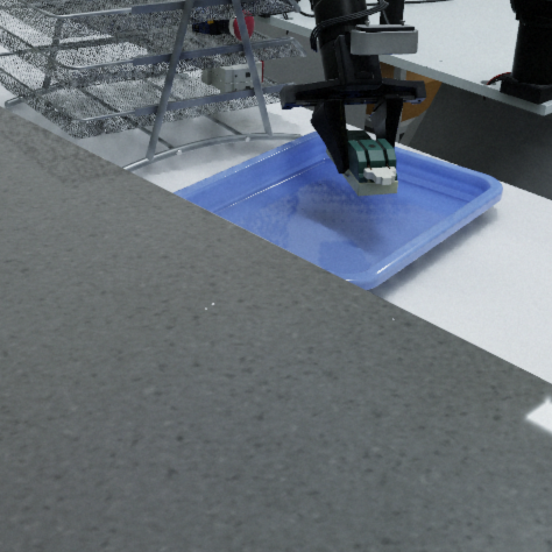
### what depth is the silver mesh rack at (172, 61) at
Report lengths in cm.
Depth: 111.2cm.

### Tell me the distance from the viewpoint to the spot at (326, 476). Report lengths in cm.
Roughly 54.7cm from the viewpoint.

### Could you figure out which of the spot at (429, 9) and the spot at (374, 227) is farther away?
I think the spot at (429, 9).

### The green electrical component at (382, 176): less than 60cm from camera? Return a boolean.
False

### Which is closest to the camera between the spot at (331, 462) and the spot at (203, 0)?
The spot at (331, 462).

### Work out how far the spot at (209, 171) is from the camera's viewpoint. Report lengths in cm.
Somewhere near 117.4cm.

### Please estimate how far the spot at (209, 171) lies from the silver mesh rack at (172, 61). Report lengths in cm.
Approximately 13.7cm.

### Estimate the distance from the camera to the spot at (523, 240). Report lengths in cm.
I'd say 104.9cm.

